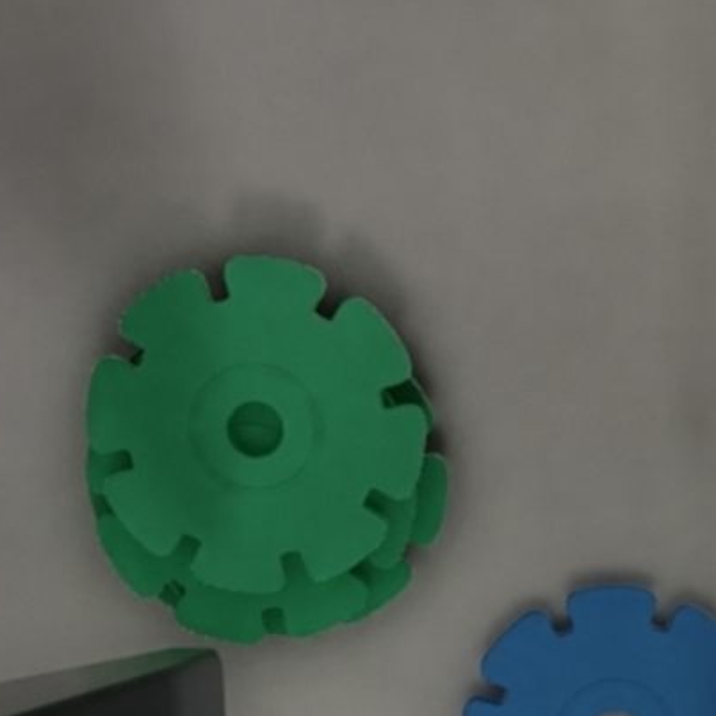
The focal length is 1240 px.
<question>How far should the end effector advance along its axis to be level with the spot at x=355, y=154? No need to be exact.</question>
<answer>The forward offset of the spot at x=355, y=154 from the gripper's fingertips along the tool axis is 1 inch.</answer>
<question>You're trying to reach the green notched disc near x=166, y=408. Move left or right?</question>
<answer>With the gripper as reference, the green notched disc near x=166, y=408 sits to the left.</answer>
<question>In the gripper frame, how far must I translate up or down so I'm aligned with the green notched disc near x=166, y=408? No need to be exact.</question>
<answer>The gripper's vertical error to the green notched disc near x=166, y=408, expressed in its own frame, is 1 inch up.</answer>
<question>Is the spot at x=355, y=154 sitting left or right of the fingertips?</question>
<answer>The spot at x=355, y=154 is positioned to the gripper's left.</answer>
